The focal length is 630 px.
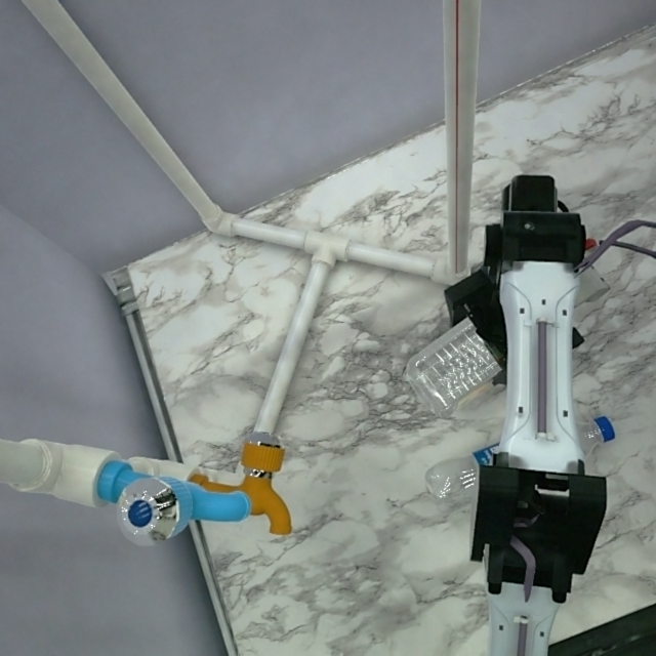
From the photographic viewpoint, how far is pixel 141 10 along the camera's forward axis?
0.633 metres

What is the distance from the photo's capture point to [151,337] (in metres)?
0.952

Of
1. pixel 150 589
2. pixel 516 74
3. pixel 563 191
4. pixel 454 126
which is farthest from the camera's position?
pixel 516 74

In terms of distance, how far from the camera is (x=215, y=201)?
96.1 centimetres

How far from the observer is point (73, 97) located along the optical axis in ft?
2.276

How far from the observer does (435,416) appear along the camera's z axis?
2.761 feet

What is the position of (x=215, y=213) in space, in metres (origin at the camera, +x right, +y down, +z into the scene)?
(-0.167, -0.170, 0.938)

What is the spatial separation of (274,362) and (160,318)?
7.75 inches

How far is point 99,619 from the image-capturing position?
62.2 cm

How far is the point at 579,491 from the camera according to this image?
454 mm

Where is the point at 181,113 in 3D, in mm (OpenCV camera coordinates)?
(-180, -264, 775)

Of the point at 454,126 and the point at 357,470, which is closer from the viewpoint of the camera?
the point at 454,126

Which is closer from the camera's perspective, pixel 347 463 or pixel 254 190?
pixel 347 463

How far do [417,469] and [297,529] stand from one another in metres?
0.176

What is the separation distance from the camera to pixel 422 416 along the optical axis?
84.4 cm

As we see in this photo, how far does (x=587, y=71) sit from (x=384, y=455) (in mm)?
658

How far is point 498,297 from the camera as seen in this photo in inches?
26.27

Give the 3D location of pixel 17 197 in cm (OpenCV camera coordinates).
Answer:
(-39.1, -16.5, 79.4)

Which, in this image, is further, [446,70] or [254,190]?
[254,190]

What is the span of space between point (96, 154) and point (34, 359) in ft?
0.866

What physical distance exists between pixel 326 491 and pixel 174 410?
0.251 m

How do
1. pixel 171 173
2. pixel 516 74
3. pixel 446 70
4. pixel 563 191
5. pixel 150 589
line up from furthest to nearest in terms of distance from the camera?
pixel 516 74 > pixel 563 191 > pixel 171 173 > pixel 150 589 > pixel 446 70

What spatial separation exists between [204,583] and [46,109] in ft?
2.150
